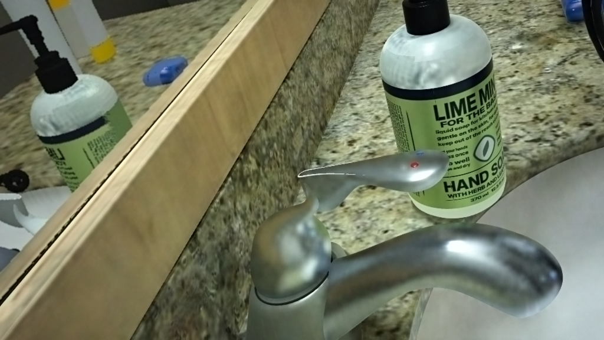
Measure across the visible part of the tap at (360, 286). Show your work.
Physical span ≈ 15.2 cm
Opposite edges: (248, 302), (557, 260)
Span in pixels = √((557 − 248)² + (302 − 260)²) = 312 px
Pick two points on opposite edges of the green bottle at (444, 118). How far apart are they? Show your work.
Physical span ≈ 6.5 cm
Opposite edges: (393, 129), (498, 107)
Span in pixels = √((498 − 393)² + (129 − 107)²) = 107 px
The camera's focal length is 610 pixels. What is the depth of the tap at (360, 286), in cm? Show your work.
Distance from the camera = focal length × physical span / span in pixels = 610 × 15.2 / 312 = 29.7 cm
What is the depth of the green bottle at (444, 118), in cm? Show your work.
Distance from the camera = focal length × physical span / span in pixels = 610 × 6.5 / 107 = 37.1 cm
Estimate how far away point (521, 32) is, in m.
0.617
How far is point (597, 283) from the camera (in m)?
0.488
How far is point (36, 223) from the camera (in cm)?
25.5
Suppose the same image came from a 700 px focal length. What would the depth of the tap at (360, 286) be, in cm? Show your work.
Distance from the camera = focal length × physical span / span in pixels = 700 × 15.2 / 312 = 34.1 cm
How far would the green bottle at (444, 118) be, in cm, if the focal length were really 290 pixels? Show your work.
Distance from the camera = focal length × physical span / span in pixels = 290 × 6.5 / 107 = 17.6 cm
